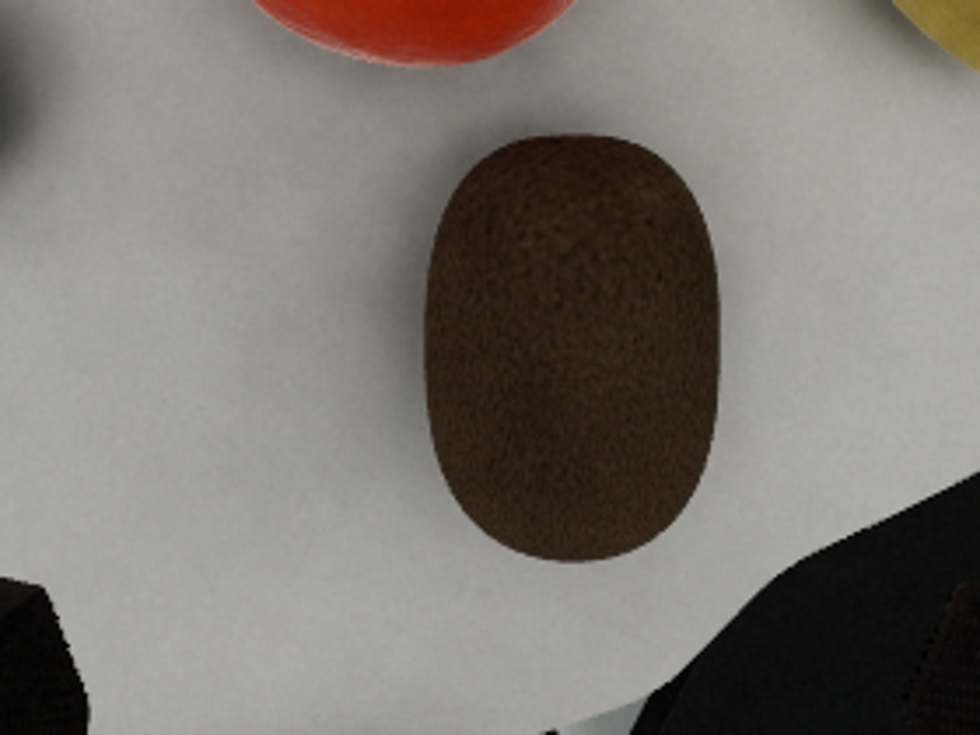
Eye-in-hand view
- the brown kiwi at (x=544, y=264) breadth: 50 millimeters
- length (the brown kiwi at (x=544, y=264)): 72 millimeters
